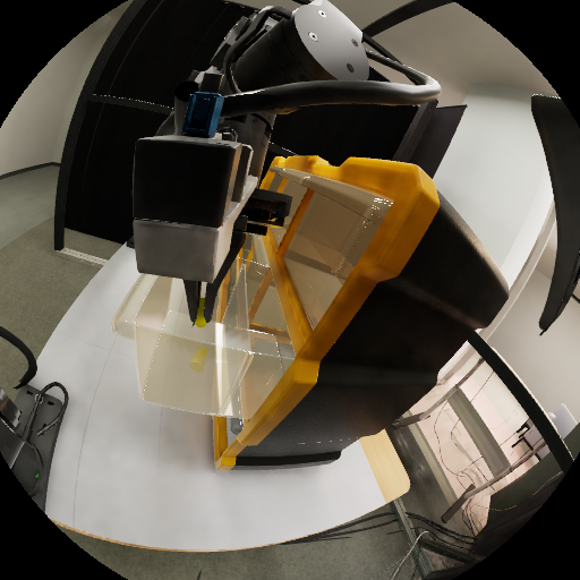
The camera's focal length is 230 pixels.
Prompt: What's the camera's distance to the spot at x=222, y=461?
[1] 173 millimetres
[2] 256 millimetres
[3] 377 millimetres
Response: [1]

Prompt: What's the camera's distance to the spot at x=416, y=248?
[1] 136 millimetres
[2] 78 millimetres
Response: [2]

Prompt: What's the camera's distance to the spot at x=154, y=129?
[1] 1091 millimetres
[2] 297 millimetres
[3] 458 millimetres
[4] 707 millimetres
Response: [1]

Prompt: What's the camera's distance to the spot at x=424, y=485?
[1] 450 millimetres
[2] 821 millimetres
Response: [2]

